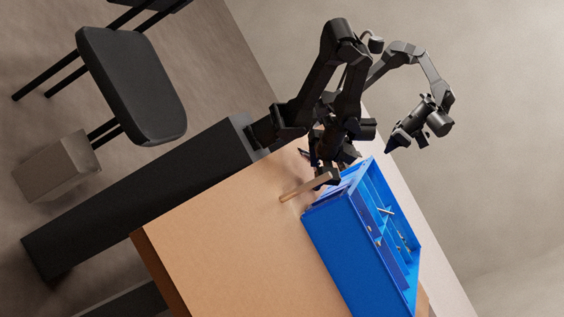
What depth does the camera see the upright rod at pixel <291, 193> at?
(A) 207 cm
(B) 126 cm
B
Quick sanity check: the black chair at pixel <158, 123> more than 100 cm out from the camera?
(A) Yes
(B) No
A
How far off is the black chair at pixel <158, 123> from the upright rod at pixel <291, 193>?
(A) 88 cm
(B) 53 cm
B
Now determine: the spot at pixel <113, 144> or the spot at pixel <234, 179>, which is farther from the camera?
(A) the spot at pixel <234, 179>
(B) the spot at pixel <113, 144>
B
